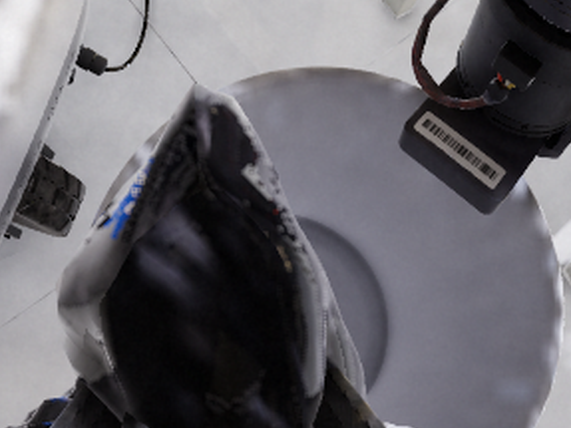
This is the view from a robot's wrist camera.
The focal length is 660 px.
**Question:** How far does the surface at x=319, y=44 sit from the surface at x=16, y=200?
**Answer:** 356 millimetres

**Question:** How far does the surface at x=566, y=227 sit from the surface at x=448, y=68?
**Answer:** 204 millimetres

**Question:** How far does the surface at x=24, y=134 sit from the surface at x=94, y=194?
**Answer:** 208 millimetres

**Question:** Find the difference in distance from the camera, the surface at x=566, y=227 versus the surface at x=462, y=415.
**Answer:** 295 millimetres

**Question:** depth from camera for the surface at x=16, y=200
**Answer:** 411 millimetres

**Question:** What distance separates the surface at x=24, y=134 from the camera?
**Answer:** 385 millimetres

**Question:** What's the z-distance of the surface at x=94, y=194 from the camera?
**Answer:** 590 millimetres

